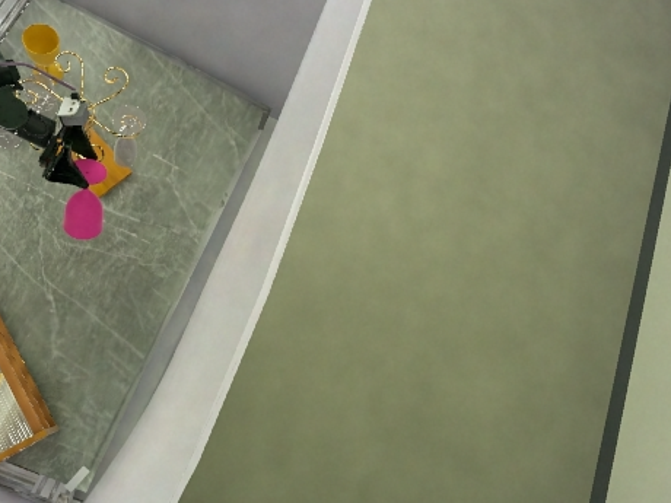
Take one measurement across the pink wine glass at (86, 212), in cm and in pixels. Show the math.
Physical span ≈ 7.9 cm
Opposite edges: (64, 212), (103, 212)
Span in the image = 103 − 64 = 39 px
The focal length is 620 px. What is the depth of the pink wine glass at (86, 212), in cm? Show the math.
Distance = focal length × physical span ÷ span in the image = 620 × 7.9 ÷ 39 = 125.6 cm
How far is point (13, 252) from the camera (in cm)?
152.2
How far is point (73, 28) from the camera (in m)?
1.70
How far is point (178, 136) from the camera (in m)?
1.72
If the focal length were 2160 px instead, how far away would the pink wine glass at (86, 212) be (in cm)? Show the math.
Distance = focal length × physical span ÷ span in the image = 2160 × 7.9 ÷ 39 = 437.5 cm
